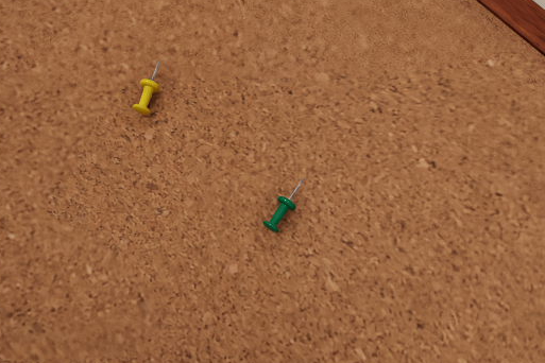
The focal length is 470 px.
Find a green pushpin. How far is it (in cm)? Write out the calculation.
Location: (277, 218)
Edge pixels: (267, 228), (302, 182)
Size in pixels = sqrt((302 - 267)^2 + (228 - 182)^2) = 58 px
Actual size ≈ 2.3 cm
Depth = focal length * actual size / size in pixels = 470 * 2.3 / 58 = 18.6 cm
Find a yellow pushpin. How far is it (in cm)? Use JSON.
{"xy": [146, 96], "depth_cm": 18.6}
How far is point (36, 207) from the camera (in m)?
0.176
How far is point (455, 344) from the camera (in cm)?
17.0
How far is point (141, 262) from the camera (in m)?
0.172
